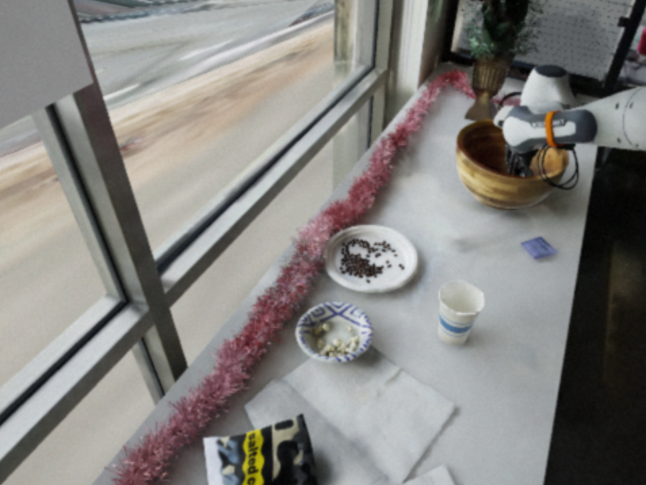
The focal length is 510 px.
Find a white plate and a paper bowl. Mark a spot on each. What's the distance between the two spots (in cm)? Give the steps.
White plate: pixel (383, 281), depth ≈ 115.5 cm
Paper bowl: pixel (344, 313), depth ≈ 105.4 cm
Difference across the image ≈ 9.8 cm
Depth difference = 115.5 − 105.4 = 10.1 cm
Distance = √(difference across the image² + depth difference²) = √(9.8² + 10.1²) = 14.1 cm
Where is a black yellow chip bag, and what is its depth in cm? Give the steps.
Location: (267, 457)
Opposite edges: (208, 481), (314, 455)
Apparent size = √((314 − 208)² + (481 − 455)²) = 109 px
Actual size ≈ 16.0 cm
Distance from the camera = focal length × actual size ÷ apparent size = 510 × 16.0 ÷ 109 = 74.9 cm
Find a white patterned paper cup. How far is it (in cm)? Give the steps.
Location: (457, 304)
Opposite edges: (461, 280), (461, 344)
Apparent size = 344 − 280 = 64 px
Actual size ≈ 13.0 cm
Distance from the camera = focal length × actual size ÷ apparent size = 510 × 13.0 ÷ 64 = 103.6 cm
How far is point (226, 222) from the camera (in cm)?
118.2
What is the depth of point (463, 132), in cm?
139.3
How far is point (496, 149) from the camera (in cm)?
149.8
